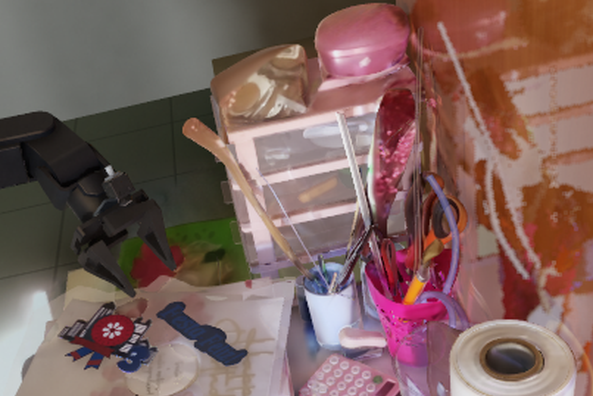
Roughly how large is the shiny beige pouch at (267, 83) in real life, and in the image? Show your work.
True span ≈ 12.5 cm
Endpoints: (212, 95), (308, 75)
Span in pixels = sqrt((308 - 212)^2 + (95 - 75)^2) = 98 px
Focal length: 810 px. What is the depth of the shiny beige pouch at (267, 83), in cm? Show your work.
Depth = focal length * true span / span in pixels = 810 * 12.5 / 98 = 103.3 cm
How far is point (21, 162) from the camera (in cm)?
101.9
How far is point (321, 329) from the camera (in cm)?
106.4
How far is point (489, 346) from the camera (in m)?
0.68
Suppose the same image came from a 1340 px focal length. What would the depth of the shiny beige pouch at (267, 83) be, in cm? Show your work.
Depth = focal length * true span / span in pixels = 1340 * 12.5 / 98 = 170.9 cm
